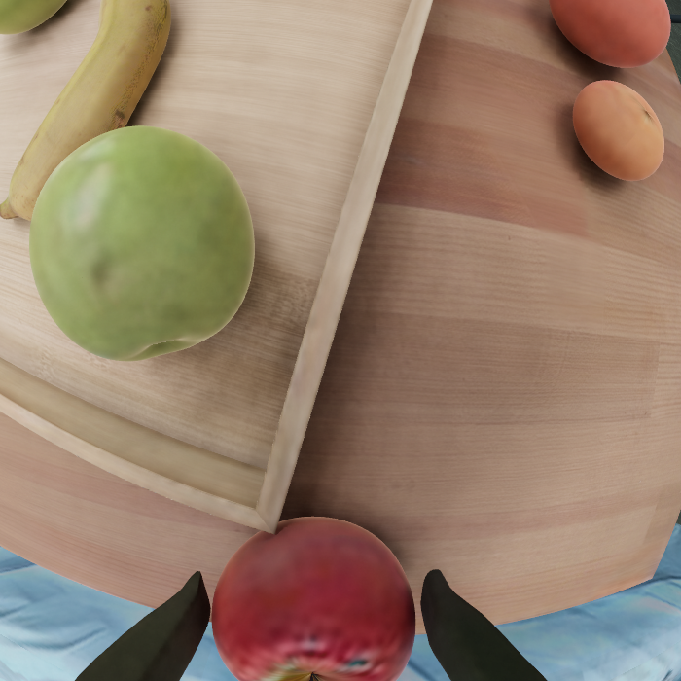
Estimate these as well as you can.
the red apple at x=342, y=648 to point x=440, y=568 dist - 0.090m
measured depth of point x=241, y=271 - 0.094m
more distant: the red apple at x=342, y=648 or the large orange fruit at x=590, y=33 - the large orange fruit
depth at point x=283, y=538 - 0.107m
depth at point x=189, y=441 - 0.140m
